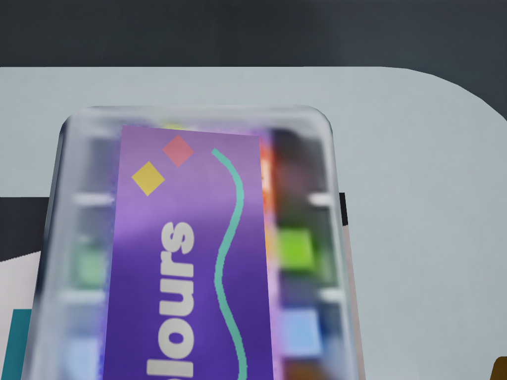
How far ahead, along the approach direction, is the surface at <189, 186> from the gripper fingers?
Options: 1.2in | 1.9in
1.9in
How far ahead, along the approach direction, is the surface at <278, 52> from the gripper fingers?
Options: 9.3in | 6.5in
6.5in
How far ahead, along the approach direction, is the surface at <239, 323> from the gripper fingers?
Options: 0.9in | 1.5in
0.9in
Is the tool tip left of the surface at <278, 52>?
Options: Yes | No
Yes
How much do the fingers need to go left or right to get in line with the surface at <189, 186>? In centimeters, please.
Left: 1.4cm.
